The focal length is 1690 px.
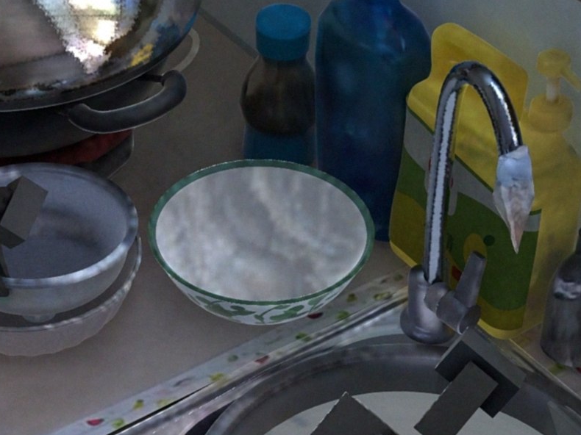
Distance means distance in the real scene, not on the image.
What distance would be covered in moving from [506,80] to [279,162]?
9.42 inches

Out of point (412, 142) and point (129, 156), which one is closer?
point (412, 142)

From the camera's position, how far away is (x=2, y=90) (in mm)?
1335

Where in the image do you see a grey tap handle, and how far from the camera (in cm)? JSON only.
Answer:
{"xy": [463, 309], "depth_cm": 135.2}

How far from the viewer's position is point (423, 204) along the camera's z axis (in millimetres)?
1414

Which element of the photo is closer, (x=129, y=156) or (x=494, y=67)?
(x=494, y=67)

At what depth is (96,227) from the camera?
140.8cm

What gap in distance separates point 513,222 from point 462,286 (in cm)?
20.6

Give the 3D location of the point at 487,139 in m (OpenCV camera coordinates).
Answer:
(0.155, -0.062, 1.332)

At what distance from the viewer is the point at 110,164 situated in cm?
150.2

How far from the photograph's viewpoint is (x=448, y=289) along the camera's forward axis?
4.501ft

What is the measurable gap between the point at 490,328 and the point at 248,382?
206 millimetres

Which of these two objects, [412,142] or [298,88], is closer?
[412,142]

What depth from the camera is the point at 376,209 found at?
1.479 meters

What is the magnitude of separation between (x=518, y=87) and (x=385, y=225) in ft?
0.715

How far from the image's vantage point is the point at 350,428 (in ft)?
3.069

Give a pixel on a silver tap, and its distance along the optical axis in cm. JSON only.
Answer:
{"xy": [423, 312], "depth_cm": 139.4}

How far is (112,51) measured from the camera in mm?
1362

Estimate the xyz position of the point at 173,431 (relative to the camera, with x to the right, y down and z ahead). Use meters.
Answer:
(-0.091, 0.167, 1.322)

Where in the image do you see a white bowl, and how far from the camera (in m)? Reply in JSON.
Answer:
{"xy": [256, 268], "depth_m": 1.458}
